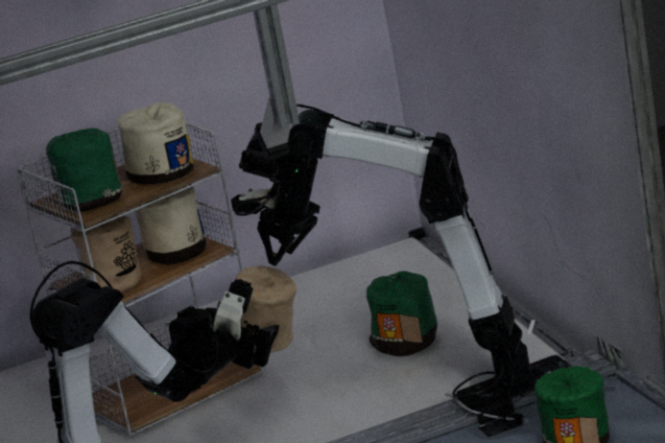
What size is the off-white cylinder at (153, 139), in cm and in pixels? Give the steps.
Real span ≈ 14.7 cm
Edge pixels: (147, 106), (162, 183)
Span in pixels = √((162 - 147)² + (183 - 106)²) = 78 px
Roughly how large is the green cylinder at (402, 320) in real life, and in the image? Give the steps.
Real span ≈ 15.5 cm
Edge pixels: (400, 271), (404, 355)
Span in pixels = √((404 - 400)² + (355 - 271)²) = 84 px
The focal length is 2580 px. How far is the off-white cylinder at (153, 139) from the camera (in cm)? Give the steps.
Depth = focal length × real span / span in pixels = 2580 × 14.7 / 78 = 486.2 cm
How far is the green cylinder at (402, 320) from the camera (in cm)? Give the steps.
Depth = focal length × real span / span in pixels = 2580 × 15.5 / 84 = 476.1 cm
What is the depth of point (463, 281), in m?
4.435
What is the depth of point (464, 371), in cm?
465.7
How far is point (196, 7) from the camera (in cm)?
374.5
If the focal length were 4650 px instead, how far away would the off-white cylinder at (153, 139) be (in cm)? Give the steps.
Depth = focal length × real span / span in pixels = 4650 × 14.7 / 78 = 876.3 cm
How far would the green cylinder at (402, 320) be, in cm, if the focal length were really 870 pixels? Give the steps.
Depth = focal length × real span / span in pixels = 870 × 15.5 / 84 = 160.5 cm
